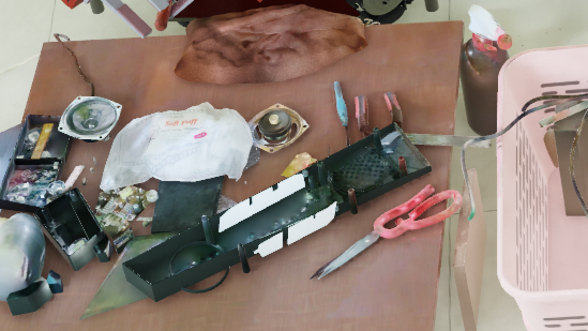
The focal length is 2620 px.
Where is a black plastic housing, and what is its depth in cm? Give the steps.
Location: (377, 153)
Endpoints: (137, 289), (415, 146)
Size in pixels = √((415 - 137)² + (289 - 146)²) = 313 px
Physical size ≈ 44.5 cm
Distance from the camera = focal length · physical size / size in pixels = 2620 · 44.5 / 313 = 372.5 cm
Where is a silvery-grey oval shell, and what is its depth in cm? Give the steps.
Location: (5, 256)
Endpoints: (7, 219), (19, 314)
Size in pixels = √((19 - 7)² + (314 - 219)²) = 96 px
Physical size ≈ 13.8 cm
Distance from the camera = focal length · physical size / size in pixels = 2620 · 13.8 / 96 = 376.6 cm
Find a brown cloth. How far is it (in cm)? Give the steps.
Location: (280, 42)
Endpoints: (180, 59), (364, 29)
Size in pixels = √((364 - 180)² + (59 - 29)²) = 186 px
Physical size ≈ 27.6 cm
Distance from the camera = focal length · physical size / size in pixels = 2620 · 27.6 / 186 = 388.8 cm
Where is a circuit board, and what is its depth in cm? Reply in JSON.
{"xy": [122, 206], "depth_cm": 371.1}
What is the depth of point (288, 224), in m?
3.62
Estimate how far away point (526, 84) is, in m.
3.71
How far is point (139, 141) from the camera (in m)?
3.77
